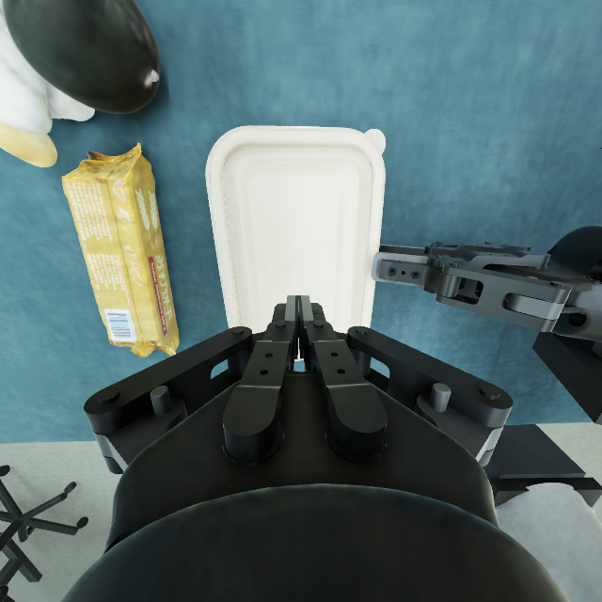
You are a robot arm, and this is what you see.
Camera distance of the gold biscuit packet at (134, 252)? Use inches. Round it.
8 in
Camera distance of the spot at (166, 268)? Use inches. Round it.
10 in
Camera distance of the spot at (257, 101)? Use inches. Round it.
8 in
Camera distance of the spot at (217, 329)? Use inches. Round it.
12 in
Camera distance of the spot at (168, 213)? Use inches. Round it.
10 in
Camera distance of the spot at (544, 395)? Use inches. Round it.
14 in
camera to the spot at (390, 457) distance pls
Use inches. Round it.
2 in
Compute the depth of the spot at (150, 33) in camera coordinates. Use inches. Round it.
7 in
